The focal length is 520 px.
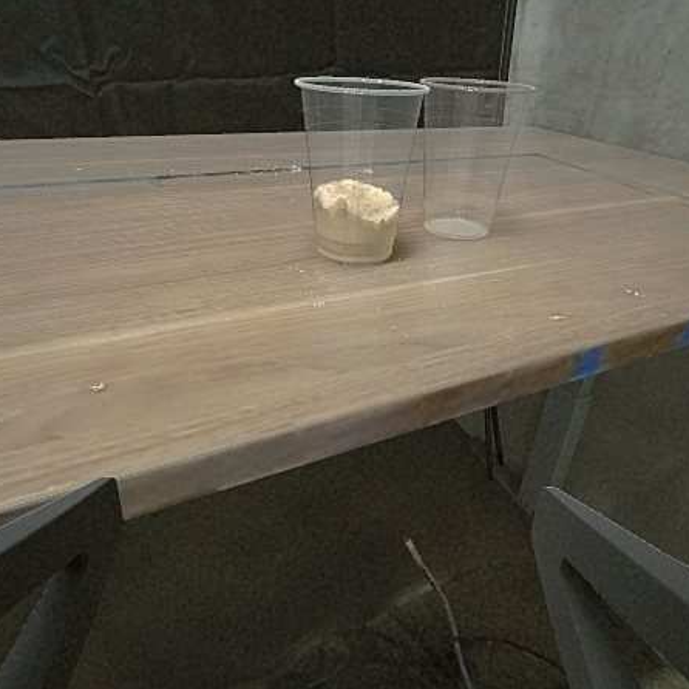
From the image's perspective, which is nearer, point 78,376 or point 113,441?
point 113,441

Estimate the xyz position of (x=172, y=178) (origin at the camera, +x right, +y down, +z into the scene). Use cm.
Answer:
(-19.7, -19.1, 59.9)

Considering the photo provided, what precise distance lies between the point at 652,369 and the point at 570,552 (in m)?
1.01

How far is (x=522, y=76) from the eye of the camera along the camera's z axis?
1.10 metres

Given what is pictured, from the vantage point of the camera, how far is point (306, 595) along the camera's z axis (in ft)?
3.63

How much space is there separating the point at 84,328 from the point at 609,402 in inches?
40.74

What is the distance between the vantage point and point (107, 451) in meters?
0.22

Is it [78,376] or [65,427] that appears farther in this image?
[78,376]

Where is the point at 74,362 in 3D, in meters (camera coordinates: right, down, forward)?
(-0.139, 0.009, 0.274)

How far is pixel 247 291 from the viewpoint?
35.4 cm

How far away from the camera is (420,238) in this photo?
45.8 centimetres

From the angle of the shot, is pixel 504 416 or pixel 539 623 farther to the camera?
pixel 504 416

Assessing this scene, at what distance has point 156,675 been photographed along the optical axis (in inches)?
38.11

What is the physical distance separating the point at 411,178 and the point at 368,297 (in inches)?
13.90

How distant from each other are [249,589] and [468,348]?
100.1cm

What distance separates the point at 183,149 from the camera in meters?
0.74

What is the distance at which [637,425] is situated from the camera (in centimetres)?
100.8
